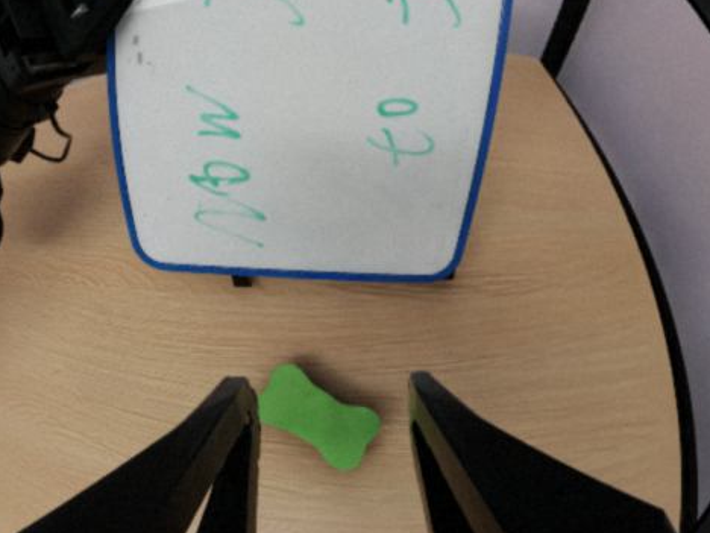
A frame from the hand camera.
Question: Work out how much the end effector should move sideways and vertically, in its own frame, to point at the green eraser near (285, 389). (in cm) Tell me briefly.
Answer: It's 2.9 cm to the left and 6.9 cm down.

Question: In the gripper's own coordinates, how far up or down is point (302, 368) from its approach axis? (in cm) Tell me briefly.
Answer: Move the gripper 7.4 cm down.

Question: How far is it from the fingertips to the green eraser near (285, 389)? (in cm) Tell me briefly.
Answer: Roughly 10.2 cm.

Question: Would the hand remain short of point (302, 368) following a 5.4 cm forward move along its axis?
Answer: Yes.

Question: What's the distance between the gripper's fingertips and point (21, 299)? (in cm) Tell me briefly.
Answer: About 34.6 cm.

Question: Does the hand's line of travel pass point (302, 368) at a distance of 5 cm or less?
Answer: No.

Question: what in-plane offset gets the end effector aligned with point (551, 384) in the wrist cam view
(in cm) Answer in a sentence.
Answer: Move the gripper 14.7 cm to the right and 8.9 cm down.

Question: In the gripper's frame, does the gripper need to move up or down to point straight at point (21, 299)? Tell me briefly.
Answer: Go down.

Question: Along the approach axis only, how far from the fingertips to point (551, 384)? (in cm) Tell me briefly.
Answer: Roughly 6.8 cm.

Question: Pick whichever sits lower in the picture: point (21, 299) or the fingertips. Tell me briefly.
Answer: The fingertips are lower in the picture.

